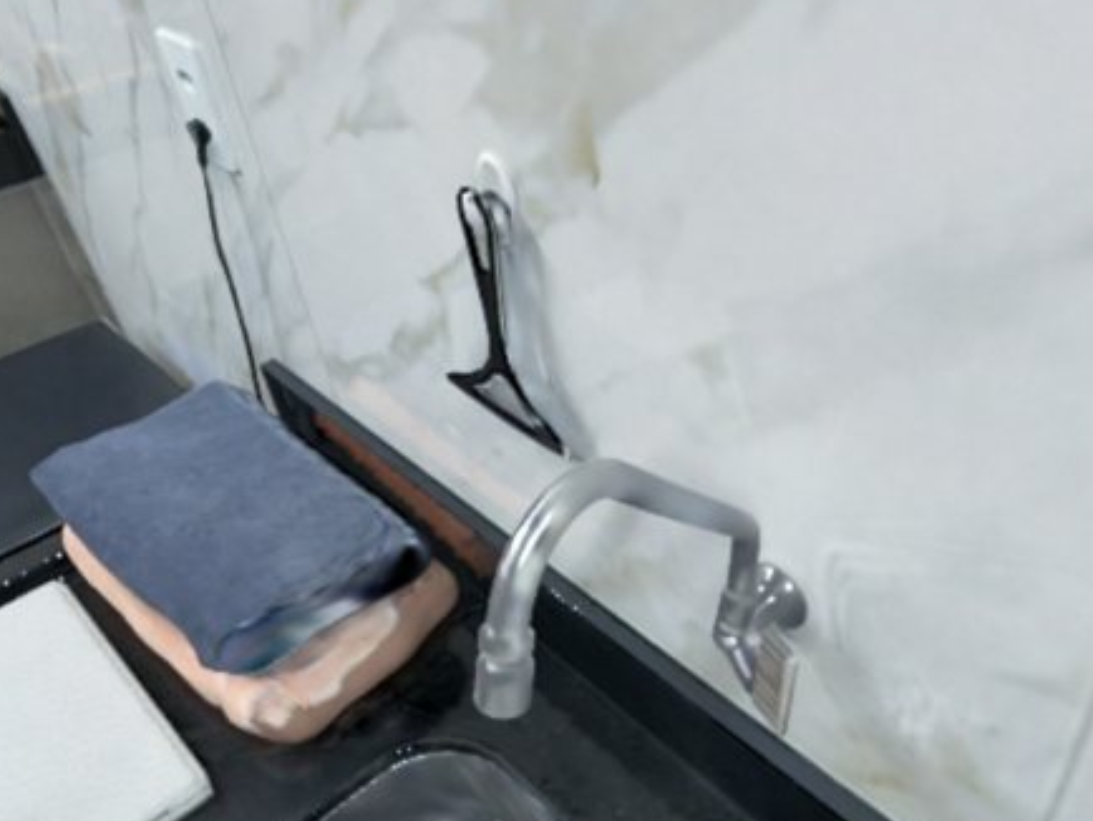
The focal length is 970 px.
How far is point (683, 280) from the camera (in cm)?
53.3
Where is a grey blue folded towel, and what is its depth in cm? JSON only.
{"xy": [192, 545], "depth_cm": 84.6}
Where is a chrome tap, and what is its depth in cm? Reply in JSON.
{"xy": [623, 482], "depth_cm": 39.7}
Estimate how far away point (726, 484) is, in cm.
60.2
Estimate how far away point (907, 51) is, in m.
0.369
